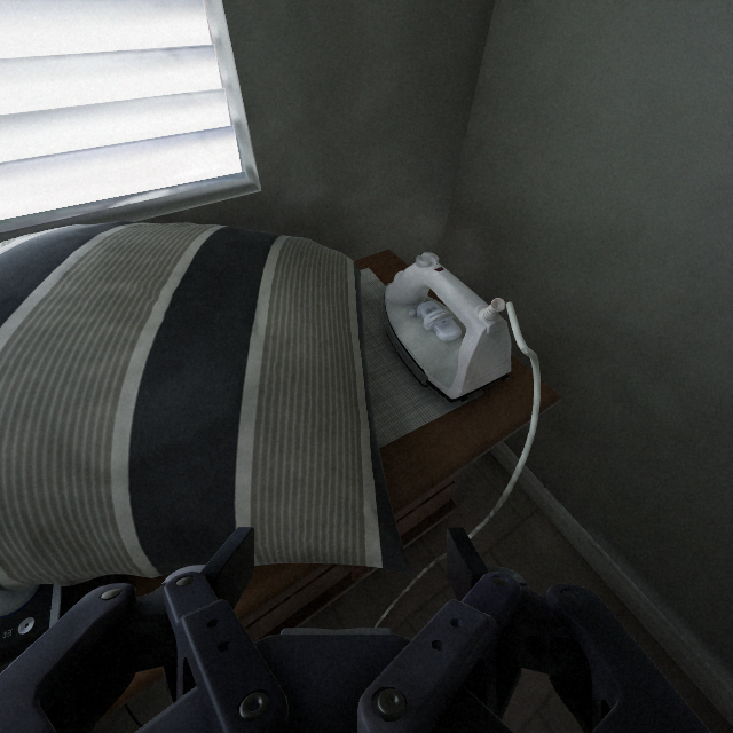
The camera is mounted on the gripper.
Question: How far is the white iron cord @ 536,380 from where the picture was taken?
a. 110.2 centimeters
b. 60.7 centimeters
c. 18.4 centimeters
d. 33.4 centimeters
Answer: d.

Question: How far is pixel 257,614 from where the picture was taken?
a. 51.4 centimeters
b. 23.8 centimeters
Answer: a.

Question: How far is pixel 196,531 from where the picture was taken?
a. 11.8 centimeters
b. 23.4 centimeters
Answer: b.

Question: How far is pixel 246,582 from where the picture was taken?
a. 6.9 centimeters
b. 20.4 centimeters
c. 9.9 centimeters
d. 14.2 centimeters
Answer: d.

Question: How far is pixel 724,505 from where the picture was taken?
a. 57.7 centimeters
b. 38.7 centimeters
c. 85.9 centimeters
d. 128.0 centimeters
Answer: a.

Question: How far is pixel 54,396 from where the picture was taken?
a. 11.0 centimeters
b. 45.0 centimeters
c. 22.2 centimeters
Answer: c.

